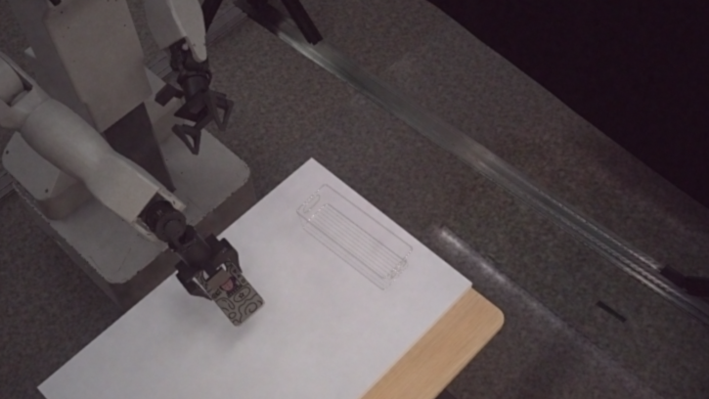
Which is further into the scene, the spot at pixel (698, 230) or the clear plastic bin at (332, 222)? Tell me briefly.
Farther: the spot at pixel (698, 230)
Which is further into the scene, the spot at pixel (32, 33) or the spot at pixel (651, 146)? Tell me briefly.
Farther: the spot at pixel (651, 146)
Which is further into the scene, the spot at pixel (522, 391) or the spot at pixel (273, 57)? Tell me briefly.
Farther: the spot at pixel (273, 57)
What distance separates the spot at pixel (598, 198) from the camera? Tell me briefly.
The camera is 9.1 ft from the spot at pixel (598, 198).
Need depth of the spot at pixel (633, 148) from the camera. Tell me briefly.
Somewhere near 9.3 ft.
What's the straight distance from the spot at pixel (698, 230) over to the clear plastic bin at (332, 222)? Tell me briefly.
Roughly 4.0 ft in a straight line.
